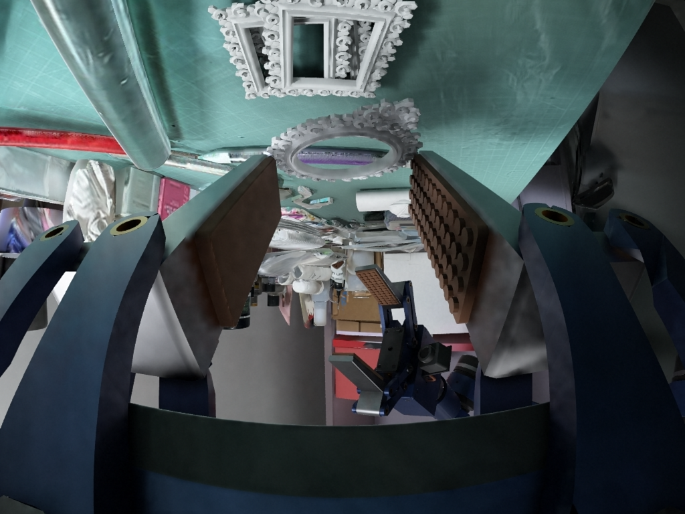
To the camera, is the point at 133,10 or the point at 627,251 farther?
the point at 133,10

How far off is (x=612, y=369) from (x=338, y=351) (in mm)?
665

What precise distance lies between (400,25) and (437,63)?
3.3 centimetres

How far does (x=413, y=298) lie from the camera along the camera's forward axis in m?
0.320

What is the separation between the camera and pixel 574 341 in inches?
0.70

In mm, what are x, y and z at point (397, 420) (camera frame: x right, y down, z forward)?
(177, 524, 925)

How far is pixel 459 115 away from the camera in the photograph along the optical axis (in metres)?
0.130

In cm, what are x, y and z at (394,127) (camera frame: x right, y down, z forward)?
(1.2, -3.1, 7.1)

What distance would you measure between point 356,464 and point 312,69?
115 millimetres

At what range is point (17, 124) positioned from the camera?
89 mm

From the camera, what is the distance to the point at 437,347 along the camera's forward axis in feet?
0.930

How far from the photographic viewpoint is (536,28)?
0.218 ft

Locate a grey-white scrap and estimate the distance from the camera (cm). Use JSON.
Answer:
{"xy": [307, 192], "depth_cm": 24.9}

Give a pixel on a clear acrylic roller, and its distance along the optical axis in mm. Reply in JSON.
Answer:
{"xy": [93, 26], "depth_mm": 41}

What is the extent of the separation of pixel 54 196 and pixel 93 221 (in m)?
0.037

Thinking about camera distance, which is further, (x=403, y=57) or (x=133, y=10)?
(x=403, y=57)

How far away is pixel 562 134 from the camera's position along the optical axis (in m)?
0.134

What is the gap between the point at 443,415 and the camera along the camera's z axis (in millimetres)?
385

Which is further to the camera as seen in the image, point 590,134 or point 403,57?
point 590,134

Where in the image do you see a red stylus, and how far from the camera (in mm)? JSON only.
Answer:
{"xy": [99, 140], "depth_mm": 114}
